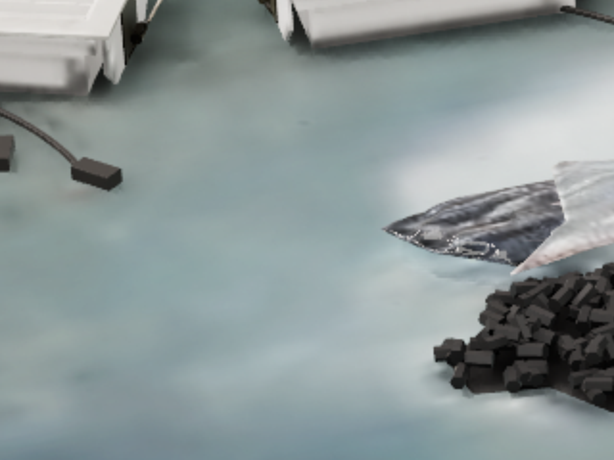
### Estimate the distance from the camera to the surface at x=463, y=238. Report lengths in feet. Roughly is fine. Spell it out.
six feet

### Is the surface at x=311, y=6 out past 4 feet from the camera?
yep

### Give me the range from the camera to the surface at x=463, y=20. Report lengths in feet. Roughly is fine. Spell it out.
seven feet

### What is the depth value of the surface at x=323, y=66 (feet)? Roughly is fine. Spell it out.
seven feet

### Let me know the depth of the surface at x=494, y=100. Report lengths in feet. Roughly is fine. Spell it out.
seven feet

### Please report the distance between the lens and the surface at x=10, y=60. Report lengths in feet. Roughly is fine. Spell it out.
seven feet

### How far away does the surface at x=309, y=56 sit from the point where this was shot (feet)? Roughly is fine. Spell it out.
seven feet

